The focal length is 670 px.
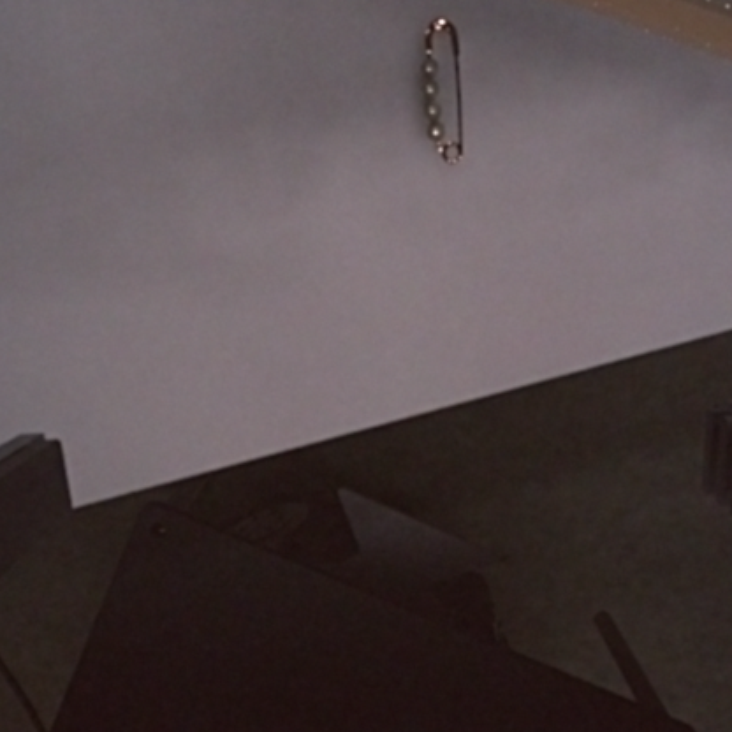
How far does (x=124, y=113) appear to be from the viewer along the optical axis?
0.660ft

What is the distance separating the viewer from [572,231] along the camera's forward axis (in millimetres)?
206

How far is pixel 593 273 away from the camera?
0.685 ft

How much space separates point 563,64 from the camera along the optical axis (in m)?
0.197

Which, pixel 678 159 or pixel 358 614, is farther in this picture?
pixel 358 614

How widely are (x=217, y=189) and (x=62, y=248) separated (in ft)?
0.172

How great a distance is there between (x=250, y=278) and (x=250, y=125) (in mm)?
45

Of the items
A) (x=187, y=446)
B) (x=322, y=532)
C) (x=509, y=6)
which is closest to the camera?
(x=509, y=6)

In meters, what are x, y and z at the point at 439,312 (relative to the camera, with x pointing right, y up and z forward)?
(0.023, 0.017, 0.212)

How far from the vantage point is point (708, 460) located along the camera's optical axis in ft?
0.303

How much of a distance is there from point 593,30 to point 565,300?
7.7cm

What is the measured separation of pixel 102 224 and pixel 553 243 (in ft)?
0.455

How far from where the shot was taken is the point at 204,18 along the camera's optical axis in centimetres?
19.6

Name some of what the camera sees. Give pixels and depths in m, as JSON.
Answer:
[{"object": "safety pin brooch", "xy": [439, 134], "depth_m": 0.196}]

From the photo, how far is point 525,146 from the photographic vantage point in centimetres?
20.1

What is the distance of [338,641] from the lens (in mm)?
533

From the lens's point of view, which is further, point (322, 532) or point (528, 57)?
point (322, 532)

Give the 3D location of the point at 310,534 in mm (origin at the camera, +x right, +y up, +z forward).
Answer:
(-59, -177, 701)
